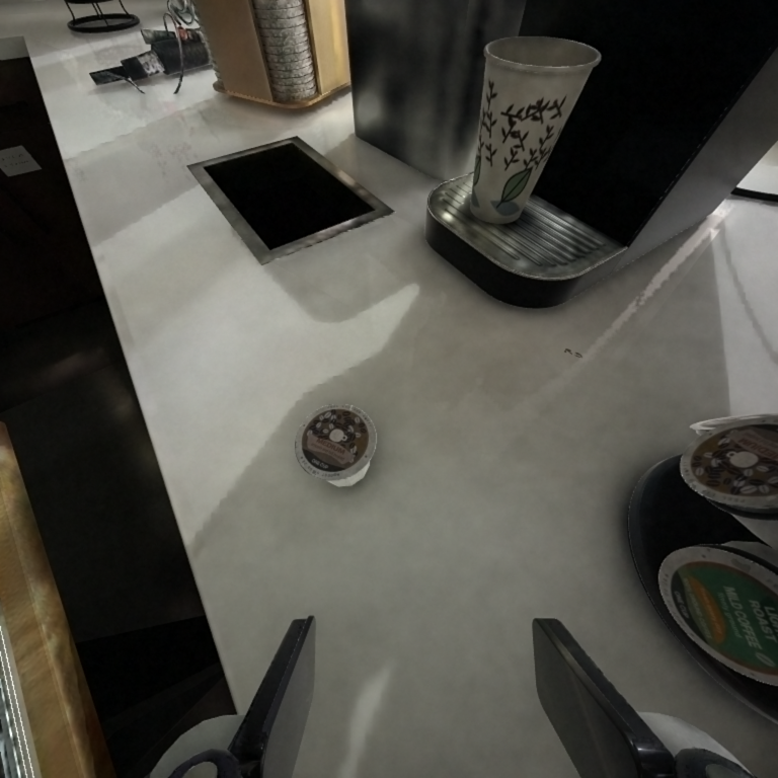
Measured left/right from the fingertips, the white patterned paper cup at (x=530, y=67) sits 0.09 metres to the right.
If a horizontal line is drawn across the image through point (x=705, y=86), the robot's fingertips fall below it.
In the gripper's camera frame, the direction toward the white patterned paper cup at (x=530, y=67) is up.
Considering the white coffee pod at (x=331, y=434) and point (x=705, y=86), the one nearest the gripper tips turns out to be the white coffee pod at (x=331, y=434).
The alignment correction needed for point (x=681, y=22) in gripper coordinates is 0.19 metres to the right and 0.34 metres up.
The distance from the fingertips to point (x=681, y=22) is 0.40 metres.
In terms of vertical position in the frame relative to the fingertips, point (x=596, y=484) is further up.
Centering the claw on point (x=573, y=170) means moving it 0.17 metres to the right and 0.32 metres up.
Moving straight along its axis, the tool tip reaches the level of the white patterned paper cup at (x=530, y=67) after 0.08 metres.
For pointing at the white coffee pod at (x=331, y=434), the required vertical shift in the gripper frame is up.
